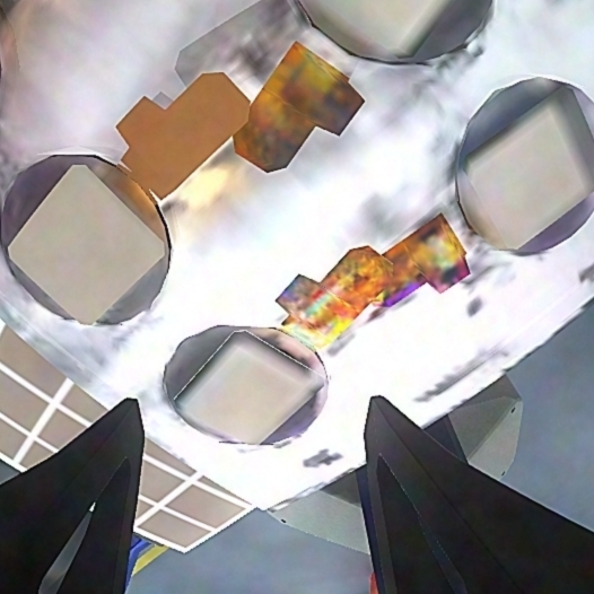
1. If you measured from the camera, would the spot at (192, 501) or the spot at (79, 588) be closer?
The spot at (79, 588).
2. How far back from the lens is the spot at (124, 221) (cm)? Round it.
9 centimeters.
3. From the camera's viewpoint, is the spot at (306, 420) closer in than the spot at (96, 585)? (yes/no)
No.
